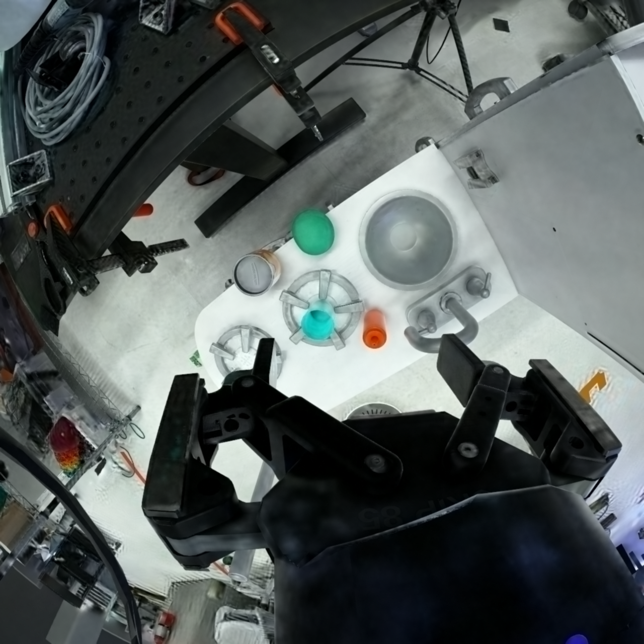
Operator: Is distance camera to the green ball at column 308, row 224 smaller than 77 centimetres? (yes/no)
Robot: Yes
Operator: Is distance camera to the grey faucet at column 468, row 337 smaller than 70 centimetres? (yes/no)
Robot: Yes
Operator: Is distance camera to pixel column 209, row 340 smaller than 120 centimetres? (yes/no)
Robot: Yes
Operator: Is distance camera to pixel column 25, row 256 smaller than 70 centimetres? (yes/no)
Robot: Yes
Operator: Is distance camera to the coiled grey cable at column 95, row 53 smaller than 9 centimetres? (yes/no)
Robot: No
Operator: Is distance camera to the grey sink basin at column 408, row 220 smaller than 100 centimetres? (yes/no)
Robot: Yes
